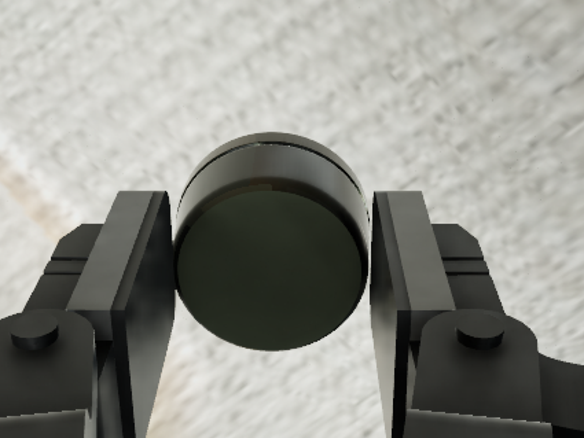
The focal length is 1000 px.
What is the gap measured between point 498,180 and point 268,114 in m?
0.080

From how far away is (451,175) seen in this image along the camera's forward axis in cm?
33.4

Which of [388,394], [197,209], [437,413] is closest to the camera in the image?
[437,413]

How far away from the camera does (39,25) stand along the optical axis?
31.4 cm

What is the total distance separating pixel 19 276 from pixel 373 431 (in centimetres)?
14.4

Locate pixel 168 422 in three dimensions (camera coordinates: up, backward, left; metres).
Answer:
(-0.077, -0.380, 0.047)

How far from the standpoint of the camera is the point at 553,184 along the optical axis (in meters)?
0.335

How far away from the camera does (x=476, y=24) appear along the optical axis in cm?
31.2

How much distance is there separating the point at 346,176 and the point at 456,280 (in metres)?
0.037

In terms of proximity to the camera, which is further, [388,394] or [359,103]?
[359,103]

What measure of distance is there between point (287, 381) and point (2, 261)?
0.366 ft

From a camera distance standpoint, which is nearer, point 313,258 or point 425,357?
point 425,357

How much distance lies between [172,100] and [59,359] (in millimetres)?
230

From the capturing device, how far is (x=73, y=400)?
0.094 meters

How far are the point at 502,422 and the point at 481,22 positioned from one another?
245 millimetres

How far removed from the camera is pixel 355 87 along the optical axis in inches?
12.65

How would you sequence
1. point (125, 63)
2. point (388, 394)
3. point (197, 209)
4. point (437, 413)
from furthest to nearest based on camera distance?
point (125, 63) → point (197, 209) → point (388, 394) → point (437, 413)

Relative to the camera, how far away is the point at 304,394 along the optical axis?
374 mm

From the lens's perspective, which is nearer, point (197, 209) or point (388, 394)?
point (388, 394)

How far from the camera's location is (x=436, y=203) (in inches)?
13.33

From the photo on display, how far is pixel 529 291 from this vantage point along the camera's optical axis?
353 mm

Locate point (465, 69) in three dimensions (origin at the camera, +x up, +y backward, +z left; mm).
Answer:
(48, -318, -55)

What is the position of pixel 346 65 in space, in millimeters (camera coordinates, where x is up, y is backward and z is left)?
(49, -318, -17)
